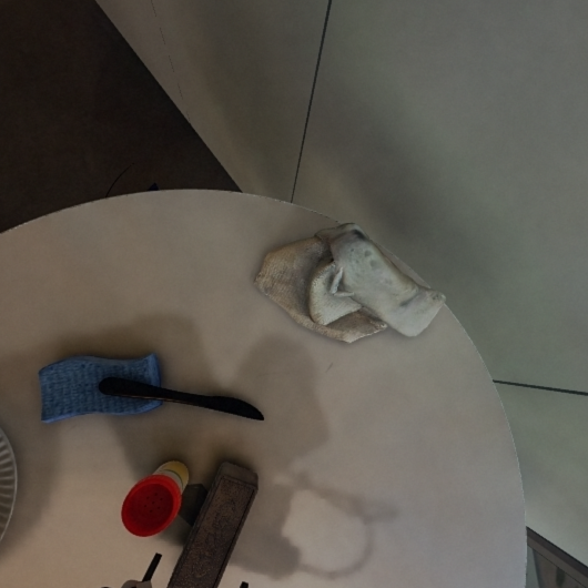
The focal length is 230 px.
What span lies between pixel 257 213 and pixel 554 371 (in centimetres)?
75.1

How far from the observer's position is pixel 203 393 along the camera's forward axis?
11.34 inches

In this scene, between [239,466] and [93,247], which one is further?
[93,247]

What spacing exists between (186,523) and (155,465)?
78 mm

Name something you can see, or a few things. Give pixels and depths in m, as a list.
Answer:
- crumpled cloth towel (302, 280): 0.336 m
- black plastic knife (151, 391): 0.259 m
- dark block eraser (230, 490): 0.238 m

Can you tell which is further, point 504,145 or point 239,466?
point 504,145

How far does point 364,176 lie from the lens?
0.675 meters

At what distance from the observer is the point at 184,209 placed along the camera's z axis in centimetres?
35.1

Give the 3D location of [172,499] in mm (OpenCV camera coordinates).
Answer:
(-124, 215, 215)

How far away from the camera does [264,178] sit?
3.960ft

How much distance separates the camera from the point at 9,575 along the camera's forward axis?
218 mm

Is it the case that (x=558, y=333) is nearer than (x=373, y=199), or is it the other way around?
(x=558, y=333)

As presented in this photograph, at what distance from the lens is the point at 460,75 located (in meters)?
0.400

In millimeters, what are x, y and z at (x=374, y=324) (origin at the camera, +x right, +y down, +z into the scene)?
(122, 53, 334)

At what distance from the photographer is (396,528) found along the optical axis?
27.2 centimetres

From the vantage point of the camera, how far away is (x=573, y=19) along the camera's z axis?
0.292m

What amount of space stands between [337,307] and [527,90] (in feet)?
1.344

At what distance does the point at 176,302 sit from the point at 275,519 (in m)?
0.310
